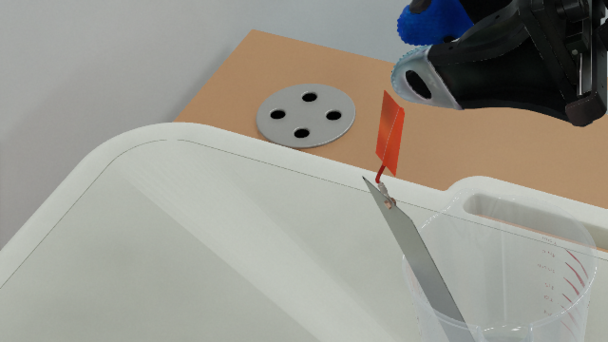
(1) farther from camera: the metal plate located at [408, 245] or the surface at [7, 5]?
Solution: The surface at [7, 5]
(2) Could you check which is nearer to the camera, the surface at [35, 124] or the surface at [297, 288]?
Solution: The surface at [297, 288]
(3) camera to the surface at [142, 265] distance pls
(Unit: metres)
Solution: 1.014 m
(4) Measure how much further back the surface at [385, 87] is relative to the surface at [77, 339]. (Unit: metres)
Solution: 0.502 m
(5) Could you estimate how far the surface at [94, 9] is from the camera? (Unit: metres)
Solution: 1.365 m
